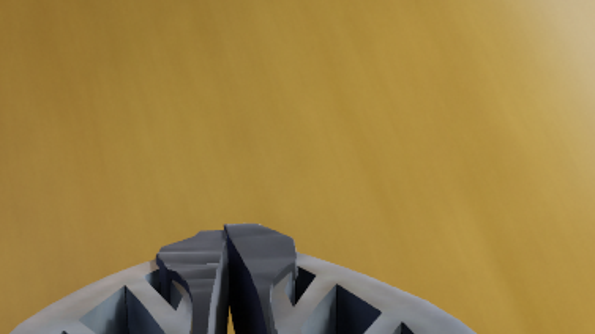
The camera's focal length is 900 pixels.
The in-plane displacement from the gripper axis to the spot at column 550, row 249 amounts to 7 cm to the right and 2 cm down.
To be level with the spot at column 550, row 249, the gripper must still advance 5 cm.
